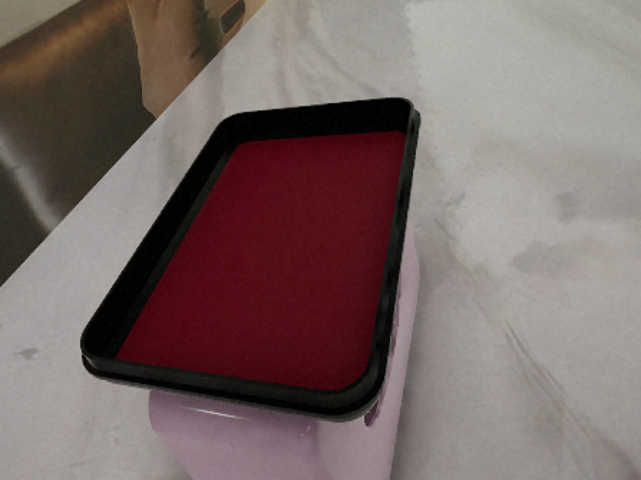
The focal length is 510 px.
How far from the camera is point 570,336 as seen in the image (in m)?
0.282

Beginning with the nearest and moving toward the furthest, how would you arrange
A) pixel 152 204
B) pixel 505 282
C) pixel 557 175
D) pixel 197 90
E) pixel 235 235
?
pixel 235 235 < pixel 505 282 < pixel 557 175 < pixel 152 204 < pixel 197 90

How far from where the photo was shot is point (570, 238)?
12.79 inches

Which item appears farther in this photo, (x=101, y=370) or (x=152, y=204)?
(x=152, y=204)

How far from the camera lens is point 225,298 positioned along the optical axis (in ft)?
0.664

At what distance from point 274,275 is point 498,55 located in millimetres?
402

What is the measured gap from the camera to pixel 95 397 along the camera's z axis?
0.334 meters

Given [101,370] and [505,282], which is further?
[505,282]

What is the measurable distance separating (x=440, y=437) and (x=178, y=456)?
0.126 meters

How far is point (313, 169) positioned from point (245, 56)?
534mm

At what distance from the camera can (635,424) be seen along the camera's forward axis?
9.72 inches

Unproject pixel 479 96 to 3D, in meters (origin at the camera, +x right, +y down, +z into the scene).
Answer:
(0.137, -0.128, 0.461)

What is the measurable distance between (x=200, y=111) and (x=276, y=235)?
45.3cm

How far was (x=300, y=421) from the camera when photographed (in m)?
0.165

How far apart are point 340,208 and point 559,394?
0.134 m

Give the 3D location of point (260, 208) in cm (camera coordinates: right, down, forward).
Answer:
(-2.9, -1.5, 23.9)

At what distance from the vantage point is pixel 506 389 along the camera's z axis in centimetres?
27.1

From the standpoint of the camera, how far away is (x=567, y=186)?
35.5cm

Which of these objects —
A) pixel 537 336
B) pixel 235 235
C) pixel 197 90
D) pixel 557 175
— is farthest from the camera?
pixel 197 90

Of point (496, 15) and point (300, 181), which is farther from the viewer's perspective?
point (496, 15)

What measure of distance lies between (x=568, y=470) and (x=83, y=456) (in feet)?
0.824

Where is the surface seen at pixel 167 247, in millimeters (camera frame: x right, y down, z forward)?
(-71, 3, 229)

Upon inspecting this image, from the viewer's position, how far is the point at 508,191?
0.367m
